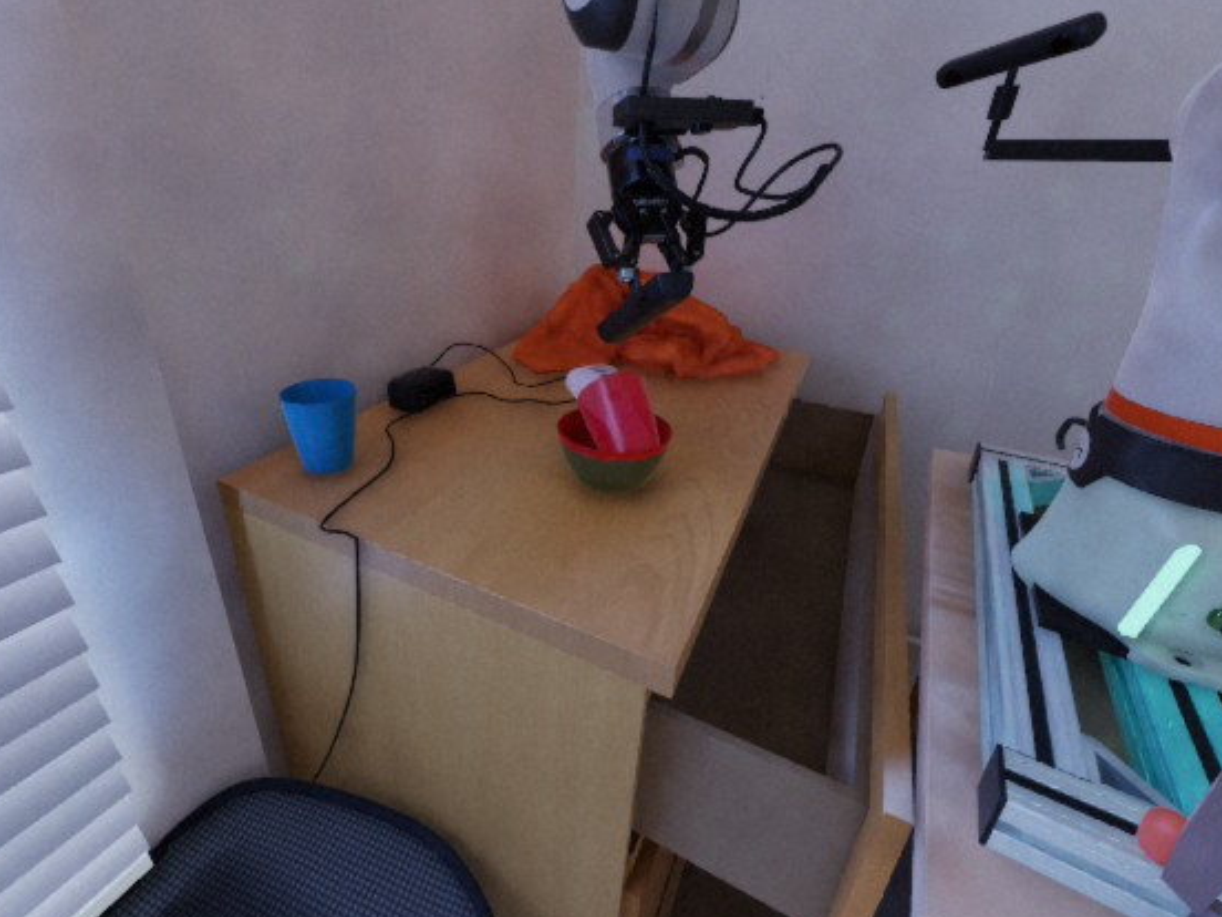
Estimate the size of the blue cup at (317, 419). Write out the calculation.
Physical size ≈ 10.5 cm
Opposite edges: (317, 379), (317, 473)
Size in pixels = 473 - 379 = 94 px
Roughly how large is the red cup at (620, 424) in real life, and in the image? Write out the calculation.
Physical size ≈ 8.0 cm
Opposite edges: (606, 376), (628, 451)
Size in pixels = sqrt((628 - 606)^2 + (451 - 376)^2) = 78 px
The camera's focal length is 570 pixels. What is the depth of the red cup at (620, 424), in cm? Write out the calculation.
Depth = focal length * physical size / size in pixels = 570 * 8.0 / 78 = 58.5 cm
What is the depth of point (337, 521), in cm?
52.8
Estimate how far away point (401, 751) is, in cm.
60.3
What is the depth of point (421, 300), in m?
0.87
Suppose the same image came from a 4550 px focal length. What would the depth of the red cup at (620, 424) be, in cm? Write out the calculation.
Depth = focal length * physical size / size in pixels = 4550 * 8.0 / 78 = 466.7 cm
